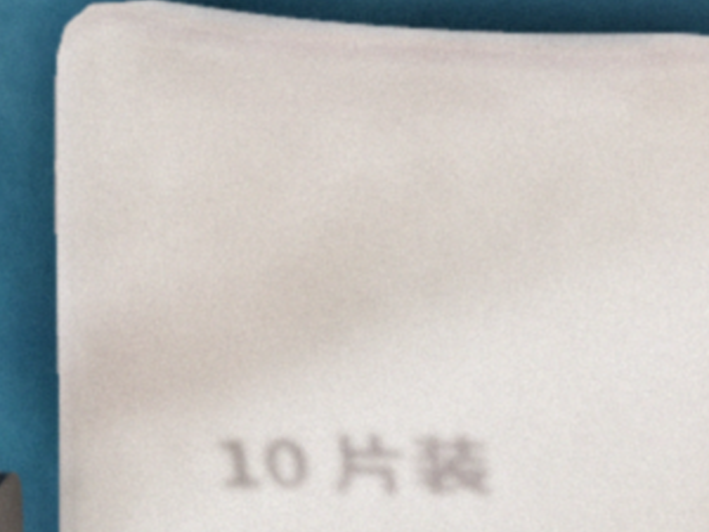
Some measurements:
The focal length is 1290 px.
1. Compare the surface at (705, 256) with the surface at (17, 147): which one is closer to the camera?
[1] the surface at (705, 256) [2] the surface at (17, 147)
1
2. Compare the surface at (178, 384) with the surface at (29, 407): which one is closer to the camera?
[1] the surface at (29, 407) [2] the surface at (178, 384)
2
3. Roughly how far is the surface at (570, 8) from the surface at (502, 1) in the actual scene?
0.3in
